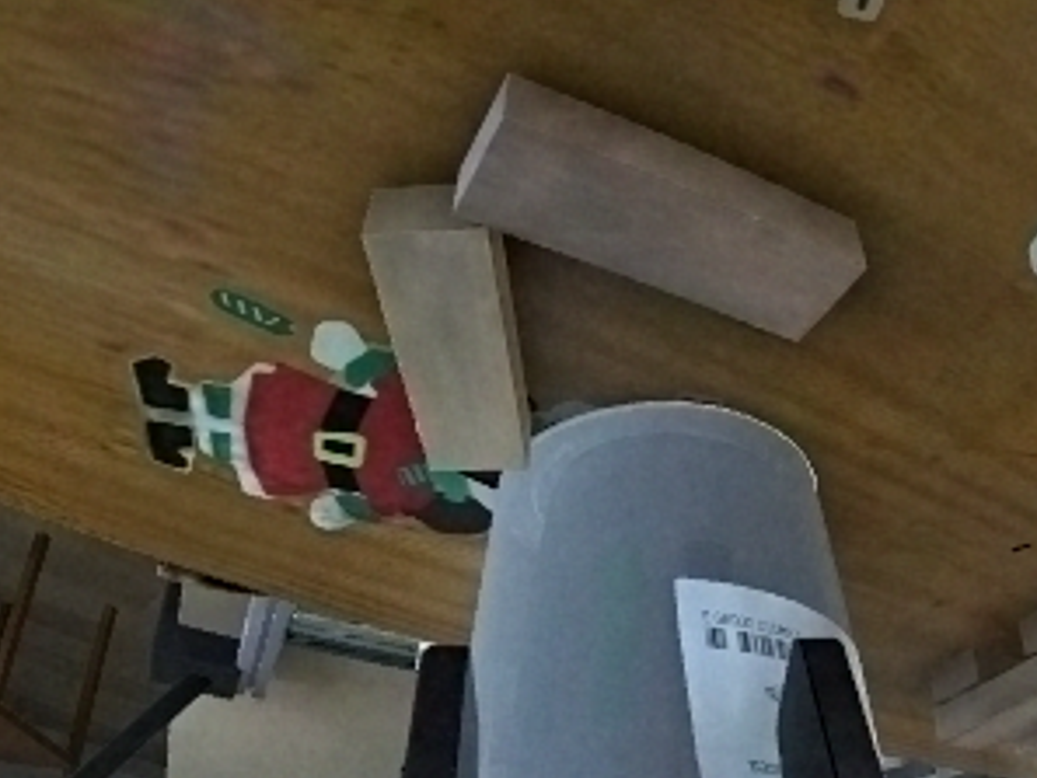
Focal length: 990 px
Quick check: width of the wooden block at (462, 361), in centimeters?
2.6 cm
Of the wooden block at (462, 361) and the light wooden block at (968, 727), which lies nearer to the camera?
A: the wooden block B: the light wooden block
A
